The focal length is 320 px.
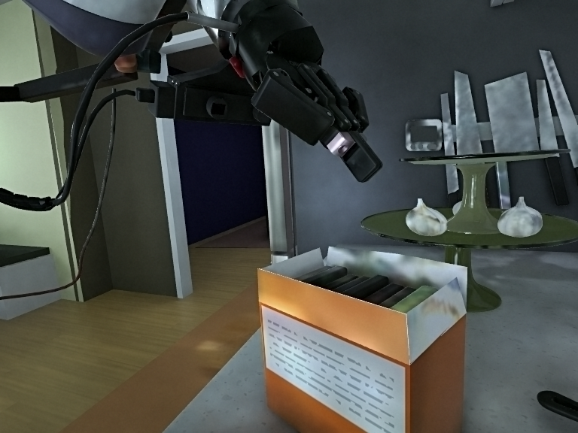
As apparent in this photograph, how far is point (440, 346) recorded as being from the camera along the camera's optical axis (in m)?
0.210

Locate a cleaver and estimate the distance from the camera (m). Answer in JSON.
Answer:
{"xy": [508, 98], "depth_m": 0.654}

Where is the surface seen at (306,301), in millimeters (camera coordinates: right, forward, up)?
(13, 232, -61)

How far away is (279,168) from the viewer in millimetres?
898

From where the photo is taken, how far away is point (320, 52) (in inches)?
11.77

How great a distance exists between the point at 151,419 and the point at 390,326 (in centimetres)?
169.8

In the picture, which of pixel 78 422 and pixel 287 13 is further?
pixel 78 422

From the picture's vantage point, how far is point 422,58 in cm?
71.0

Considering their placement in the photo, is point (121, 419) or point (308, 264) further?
point (121, 419)

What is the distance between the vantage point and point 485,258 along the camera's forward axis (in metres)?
0.665

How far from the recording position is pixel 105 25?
28.4 centimetres

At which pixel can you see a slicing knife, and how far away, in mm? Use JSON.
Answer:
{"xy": [561, 111], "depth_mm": 627}

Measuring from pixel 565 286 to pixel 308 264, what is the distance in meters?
0.463

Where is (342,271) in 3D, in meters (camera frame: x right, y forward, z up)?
(0.051, 0.305, -0.052)

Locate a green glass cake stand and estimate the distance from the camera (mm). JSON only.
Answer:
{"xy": [470, 218], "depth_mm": 457}

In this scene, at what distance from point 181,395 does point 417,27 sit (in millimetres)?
1799

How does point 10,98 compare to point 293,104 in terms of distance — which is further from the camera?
point 10,98

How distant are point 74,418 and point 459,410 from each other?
1878mm

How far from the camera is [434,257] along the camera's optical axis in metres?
0.690

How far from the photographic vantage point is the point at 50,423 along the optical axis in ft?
4.886
